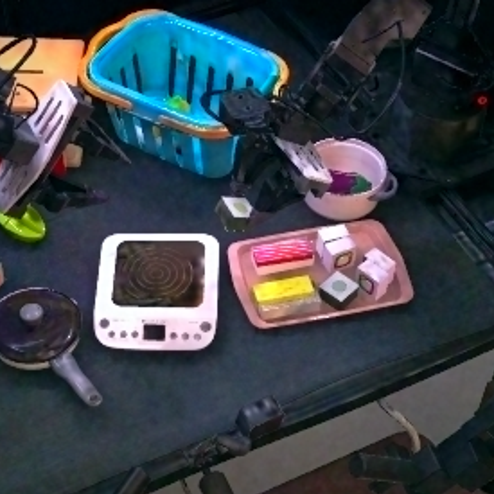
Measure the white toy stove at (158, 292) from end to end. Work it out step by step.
Real span: about 15.1 cm
Edge pixels: (97, 292), (216, 292)
Apparent span = 216 - 97 = 119 px
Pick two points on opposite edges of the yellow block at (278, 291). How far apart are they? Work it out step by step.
Real span: about 7.7 cm
Edge pixels: (253, 296), (312, 285)
Apparent span = sqrt((312 - 253)^2 + (296 - 285)^2) = 60 px
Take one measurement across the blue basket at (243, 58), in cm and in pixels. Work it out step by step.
Real span: about 19.7 cm
Edge pixels: (149, 153), (203, 25)
Apparent span = sqrt((203 - 149)^2 + (153 - 25)^2) = 139 px
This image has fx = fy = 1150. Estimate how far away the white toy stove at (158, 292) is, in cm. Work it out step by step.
Distance from the camera = focal length * real span / apparent span = 1150 * 15.1 / 119 = 145.9 cm
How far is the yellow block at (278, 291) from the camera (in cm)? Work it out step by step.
Distance from the camera = focal length * real span / apparent span = 1150 * 7.7 / 60 = 147.6 cm
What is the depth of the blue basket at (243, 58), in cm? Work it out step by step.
Distance from the camera = focal length * real span / apparent span = 1150 * 19.7 / 139 = 163.0 cm
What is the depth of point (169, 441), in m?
1.35
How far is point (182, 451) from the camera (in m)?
1.34
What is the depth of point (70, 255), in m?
1.54
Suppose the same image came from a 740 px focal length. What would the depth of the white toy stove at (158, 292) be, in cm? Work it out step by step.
Distance from the camera = focal length * real span / apparent span = 740 * 15.1 / 119 = 93.9 cm
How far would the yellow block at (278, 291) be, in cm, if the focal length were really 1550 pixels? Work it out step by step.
Distance from the camera = focal length * real span / apparent span = 1550 * 7.7 / 60 = 198.9 cm
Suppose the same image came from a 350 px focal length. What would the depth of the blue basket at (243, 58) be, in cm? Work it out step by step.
Distance from the camera = focal length * real span / apparent span = 350 * 19.7 / 139 = 49.6 cm
